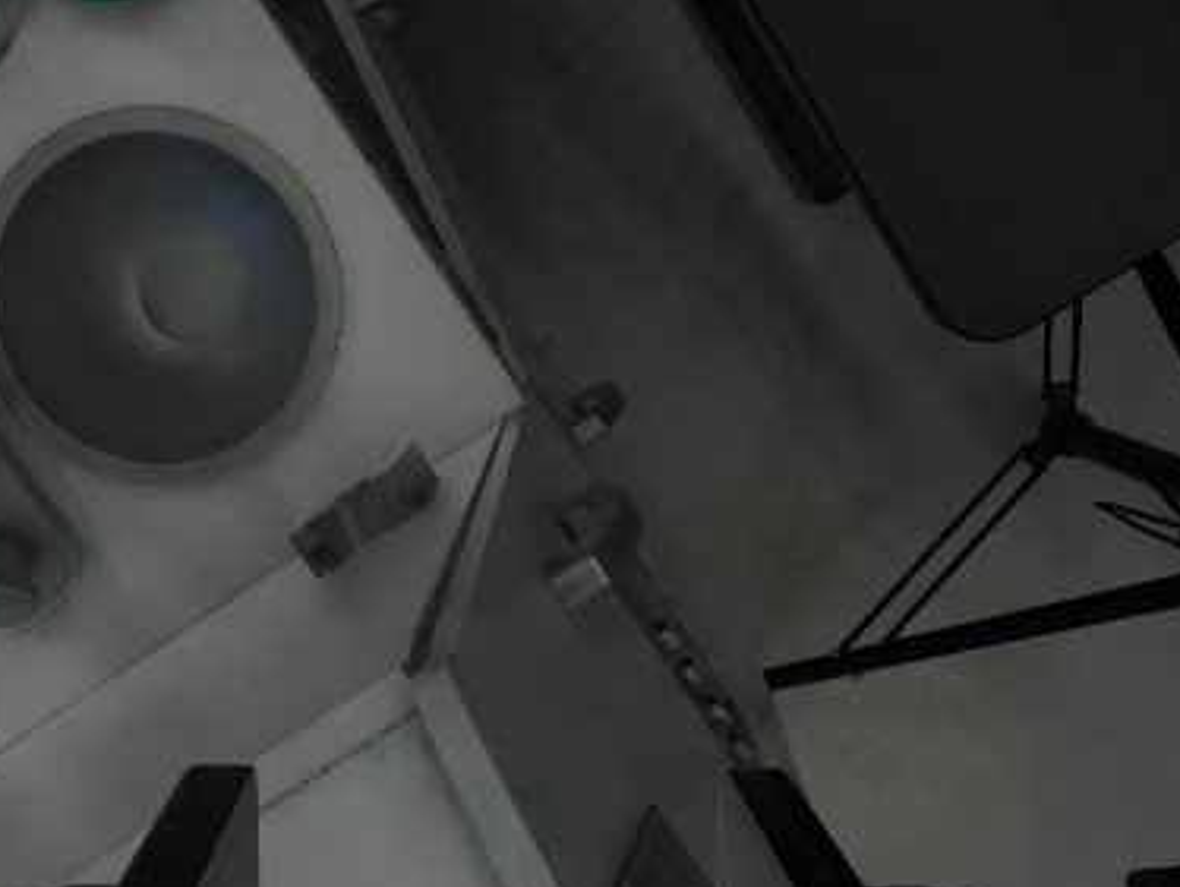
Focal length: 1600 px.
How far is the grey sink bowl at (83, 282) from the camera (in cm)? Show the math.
Real size ≈ 16.6 cm
Opposite edges: (19, 158), (293, 432)
Size in the image = √((293 − 19)² + (432 − 158)²) = 387 px
Distance = focal length × real size ÷ size in the image = 1600 × 16.6 ÷ 387 = 68.6 cm
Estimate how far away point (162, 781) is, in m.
0.38
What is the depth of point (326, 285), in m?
0.69
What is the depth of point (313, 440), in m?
0.71
